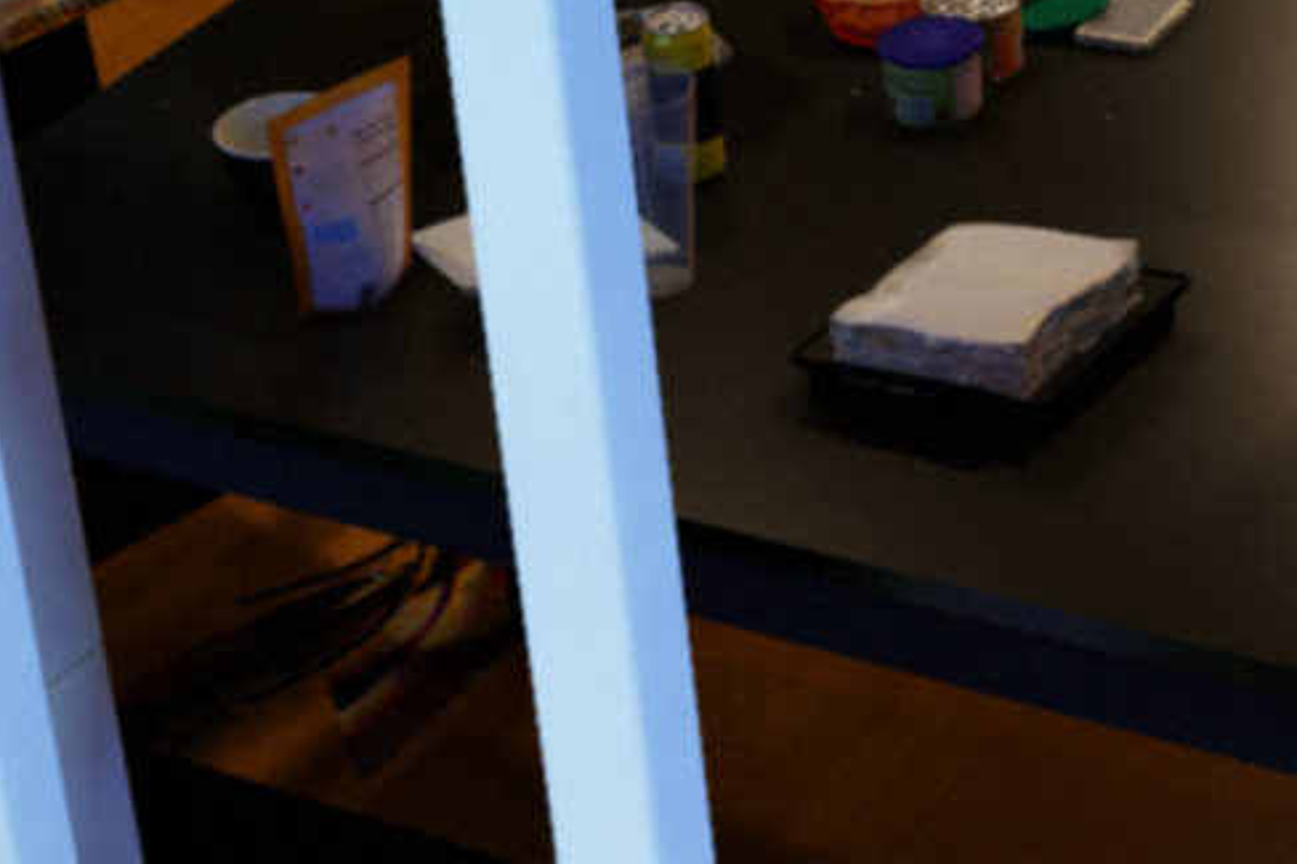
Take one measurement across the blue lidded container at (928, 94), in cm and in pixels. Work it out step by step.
Physical size ≈ 7.8 cm
Opposite edges: (885, 96), (980, 90)
Apparent size = √((980 − 885)² + (96 − 90)²) = 95 px
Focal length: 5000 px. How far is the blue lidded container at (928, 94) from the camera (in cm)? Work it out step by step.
Depth = focal length × physical size ÷ apparent size = 5000 × 7.8 ÷ 95 = 410.5 cm
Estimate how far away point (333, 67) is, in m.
4.381
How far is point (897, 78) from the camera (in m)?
4.127
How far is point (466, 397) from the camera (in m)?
3.829
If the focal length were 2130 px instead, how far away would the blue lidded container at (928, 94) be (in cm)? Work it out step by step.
Depth = focal length × physical size ÷ apparent size = 2130 × 7.8 ÷ 95 = 174.9 cm
